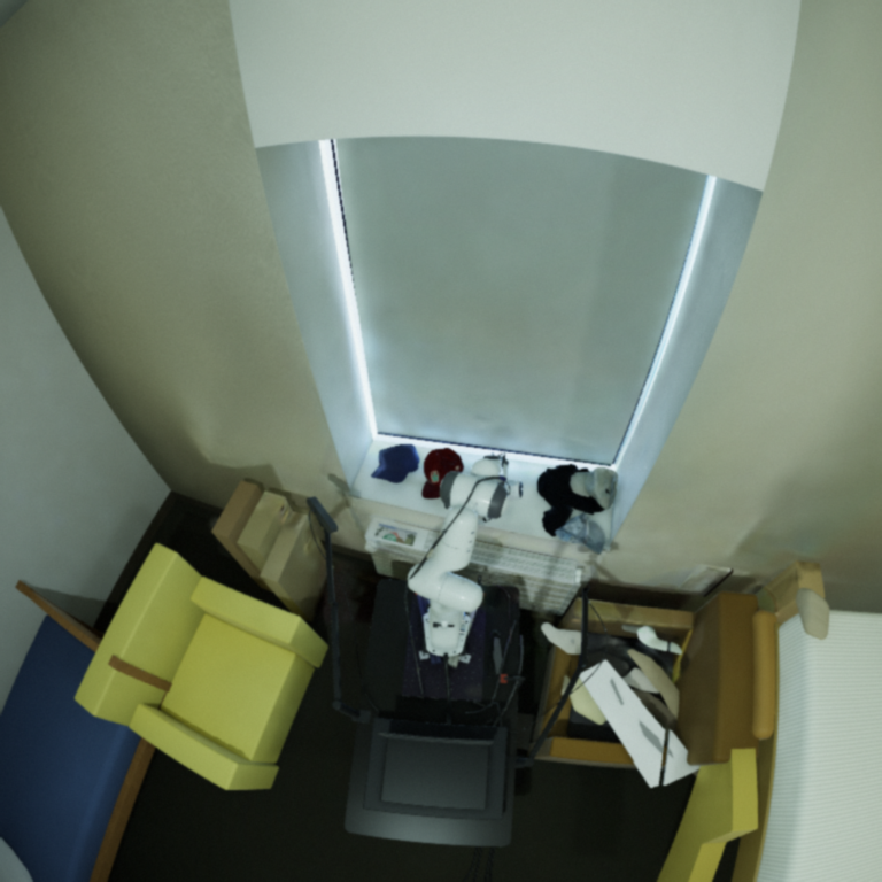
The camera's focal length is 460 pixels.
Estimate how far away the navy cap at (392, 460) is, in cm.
220.4
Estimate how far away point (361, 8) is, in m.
0.64
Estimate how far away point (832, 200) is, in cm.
64.1
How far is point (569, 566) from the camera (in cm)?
203.0
